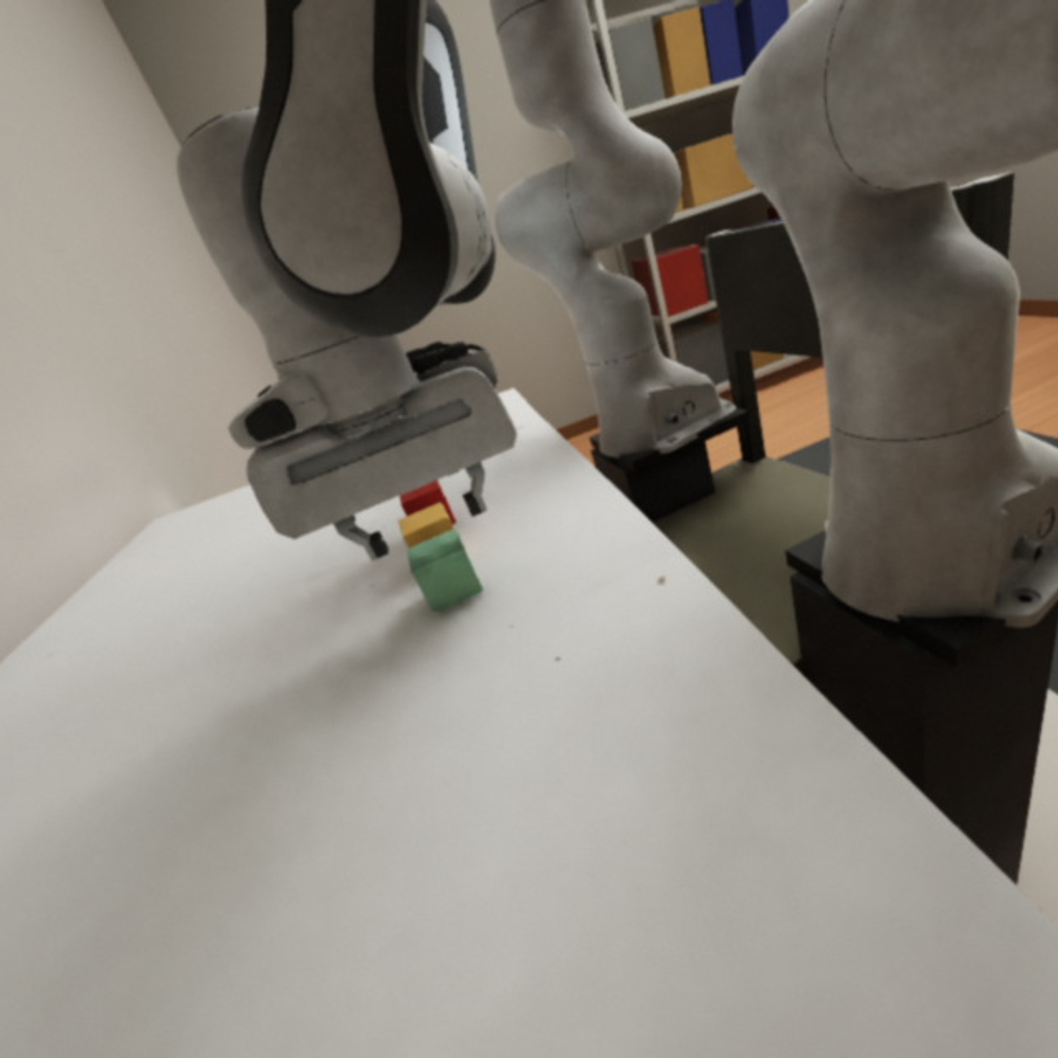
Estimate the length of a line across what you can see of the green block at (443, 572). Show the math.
True span ≈ 6.4 cm
Edge pixels: (428, 538), (457, 601)
Span in pixels = √((457 − 428)² + (601 − 538)²) = 69 px
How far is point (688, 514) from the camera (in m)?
0.85
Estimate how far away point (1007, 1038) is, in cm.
17.1
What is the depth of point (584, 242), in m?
0.71
